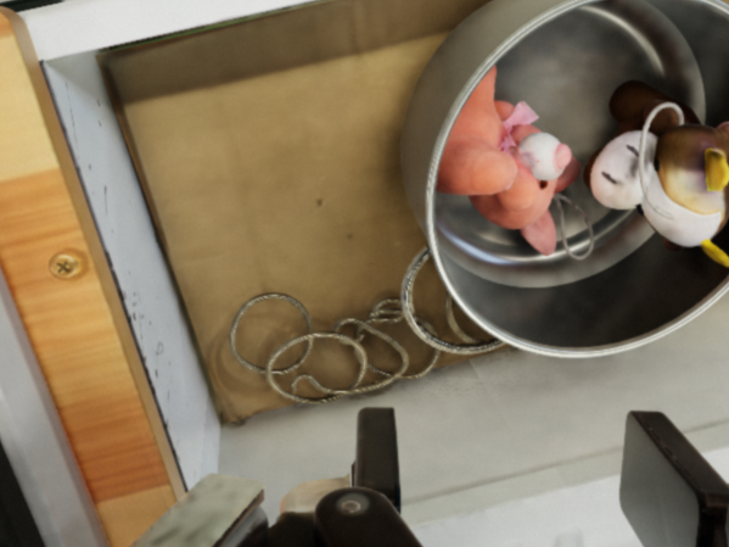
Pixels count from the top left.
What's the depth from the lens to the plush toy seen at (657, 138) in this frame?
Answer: 0.266 m.
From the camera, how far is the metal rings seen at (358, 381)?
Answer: 0.321 m.
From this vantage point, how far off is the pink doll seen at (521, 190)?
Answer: 0.254 m.
